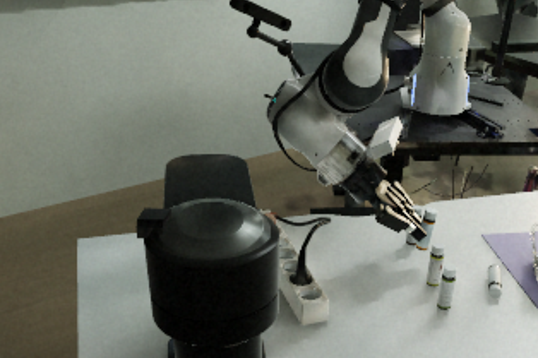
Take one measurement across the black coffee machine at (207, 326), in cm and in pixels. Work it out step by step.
True size: about 11.5 cm
Opposite edges: (164, 333), (275, 317)
Apparent size = sqrt((275 - 164)^2 + (333 - 317)^2) = 112 px
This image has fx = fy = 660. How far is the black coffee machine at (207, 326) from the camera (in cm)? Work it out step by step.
Depth = focal length * true size / apparent size = 660 * 11.5 / 112 = 67.8 cm
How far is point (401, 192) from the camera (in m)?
1.205
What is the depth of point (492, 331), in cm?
105.4
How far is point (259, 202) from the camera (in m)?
3.039
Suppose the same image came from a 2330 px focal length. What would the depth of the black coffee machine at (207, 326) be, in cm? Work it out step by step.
Depth = focal length * true size / apparent size = 2330 * 11.5 / 112 = 239.2 cm
